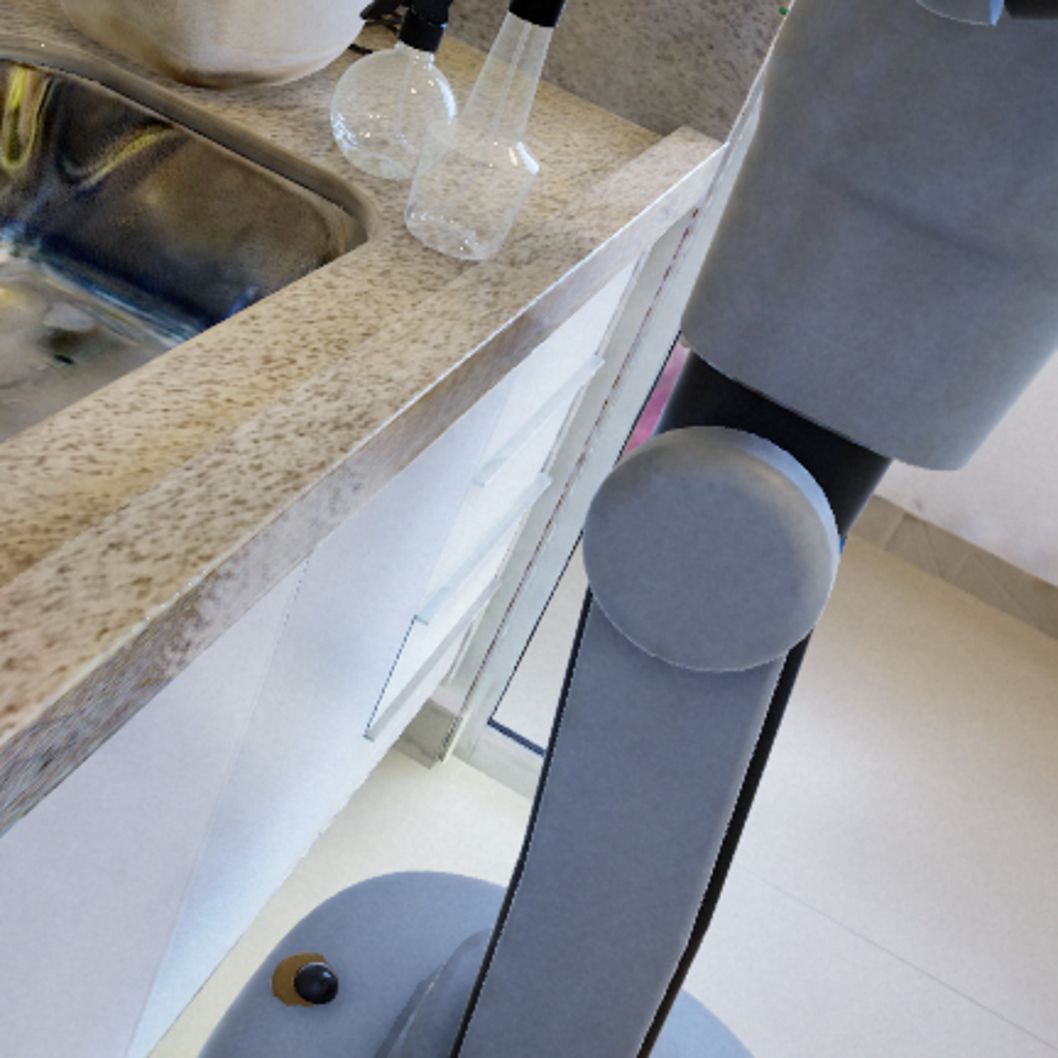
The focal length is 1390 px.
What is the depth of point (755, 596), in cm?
76.5
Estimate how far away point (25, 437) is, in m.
0.643
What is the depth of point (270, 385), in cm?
75.6
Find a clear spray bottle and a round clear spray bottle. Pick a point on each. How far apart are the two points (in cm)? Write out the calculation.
Clear spray bottle: pixel (481, 170), depth: about 94.0 cm
Round clear spray bottle: pixel (378, 126), depth: about 102.4 cm
Offset in the image plane: about 9.0 cm
Depth offset = 102.4 - 94.0 = 8.4 cm
Straight-line distance = sqrt(offset in the image plane^2 + depth offset^2) = sqrt(9.0^2 + 8.4^2) = 12.3 cm
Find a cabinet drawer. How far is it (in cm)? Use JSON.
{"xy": [466, 593], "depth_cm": 155.4}
